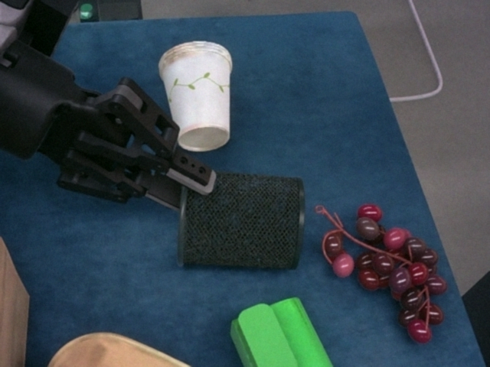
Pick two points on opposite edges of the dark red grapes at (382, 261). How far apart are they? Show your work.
Actual size ≈ 6.6 cm
Opposite edges: (362, 286), (408, 231)
Size in the image = √((408 − 362)² + (286 − 231)²) = 72 px
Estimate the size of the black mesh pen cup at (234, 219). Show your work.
Actual size ≈ 10.0 cm
Opposite edges: (179, 217), (304, 223)
Size in the image = √((304 − 179)² + (223 − 217)²) = 125 px
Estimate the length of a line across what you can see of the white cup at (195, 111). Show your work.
Actual size ≈ 10.8 cm
Opposite edges: (195, 41), (195, 151)
Size in the image = 151 − 41 = 110 px
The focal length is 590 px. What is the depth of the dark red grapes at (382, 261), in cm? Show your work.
Distance = focal length × actual size ÷ size in the image = 590 × 6.6 ÷ 72 = 54.1 cm
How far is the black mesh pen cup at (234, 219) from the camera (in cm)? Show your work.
Distance = focal length × actual size ÷ size in the image = 590 × 10.0 ÷ 125 = 47.2 cm
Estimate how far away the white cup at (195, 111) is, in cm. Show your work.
Distance = focal length × actual size ÷ size in the image = 590 × 10.8 ÷ 110 = 57.9 cm
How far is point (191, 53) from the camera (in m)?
0.570
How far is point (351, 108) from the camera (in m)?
0.635
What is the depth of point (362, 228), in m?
0.512
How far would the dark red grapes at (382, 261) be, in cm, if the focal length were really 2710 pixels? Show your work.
Distance = focal length × actual size ÷ size in the image = 2710 × 6.6 ÷ 72 = 248.4 cm
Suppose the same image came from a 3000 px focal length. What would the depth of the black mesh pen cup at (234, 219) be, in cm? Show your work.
Distance = focal length × actual size ÷ size in the image = 3000 × 10.0 ÷ 125 = 240.0 cm
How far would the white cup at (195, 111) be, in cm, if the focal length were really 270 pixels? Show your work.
Distance = focal length × actual size ÷ size in the image = 270 × 10.8 ÷ 110 = 26.5 cm
